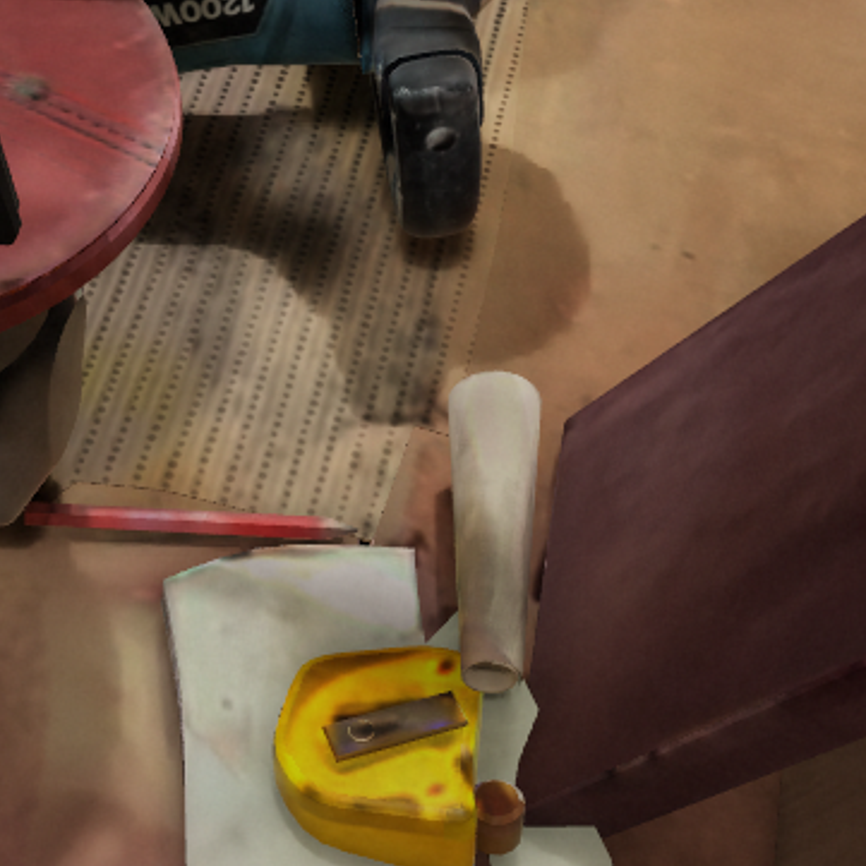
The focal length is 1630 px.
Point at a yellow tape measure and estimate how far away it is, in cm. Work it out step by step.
Position in the image: (409, 790)
Opposite edges: (288, 806), (479, 731)
Span in pixels = sqrt((479 - 288)^2 + (806 - 731)^2) = 205 px
True span ≈ 5.3 cm
Distance = focal length * true span / span in pixels = 1630 * 5.3 / 205 = 42.1 cm
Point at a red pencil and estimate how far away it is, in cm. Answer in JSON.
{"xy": [101, 514], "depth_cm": 47.2}
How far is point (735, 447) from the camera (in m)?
0.412
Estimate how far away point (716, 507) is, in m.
0.406
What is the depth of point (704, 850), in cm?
43.3
